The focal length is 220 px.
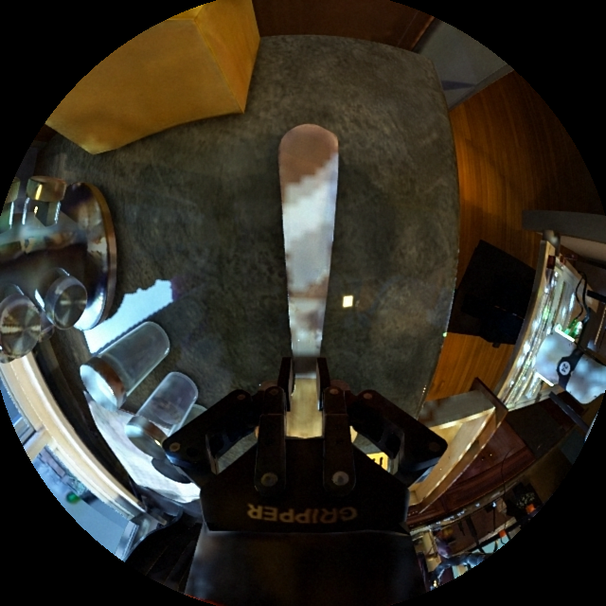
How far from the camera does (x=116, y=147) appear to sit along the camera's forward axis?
0.394 ft

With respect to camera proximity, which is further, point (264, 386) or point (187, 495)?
point (187, 495)

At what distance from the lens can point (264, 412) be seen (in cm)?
9.8

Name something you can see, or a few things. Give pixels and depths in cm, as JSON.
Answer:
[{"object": "spatula", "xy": [308, 151], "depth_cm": 11.3}, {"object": "spice jar", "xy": [171, 396], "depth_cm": 16.3}]

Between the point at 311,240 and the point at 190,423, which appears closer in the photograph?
the point at 190,423

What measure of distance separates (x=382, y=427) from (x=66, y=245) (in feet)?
0.938

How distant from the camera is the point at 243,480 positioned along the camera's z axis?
6.2 centimetres

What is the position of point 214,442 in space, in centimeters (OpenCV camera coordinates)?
(-4.9, 7.7, 9.5)

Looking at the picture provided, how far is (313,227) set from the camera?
0.128 meters

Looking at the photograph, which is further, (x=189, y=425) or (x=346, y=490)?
(x=189, y=425)

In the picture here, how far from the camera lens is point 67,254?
0.363 feet

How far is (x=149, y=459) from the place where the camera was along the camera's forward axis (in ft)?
0.742

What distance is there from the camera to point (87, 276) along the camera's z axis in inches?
5.76

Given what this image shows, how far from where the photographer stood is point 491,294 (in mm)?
765

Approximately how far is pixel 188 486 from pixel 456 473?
0.747 metres

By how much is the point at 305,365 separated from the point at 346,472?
3.89 inches

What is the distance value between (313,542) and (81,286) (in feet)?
0.737

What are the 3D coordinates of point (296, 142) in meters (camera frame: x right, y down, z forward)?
(-0.004, -0.101, 0.111)
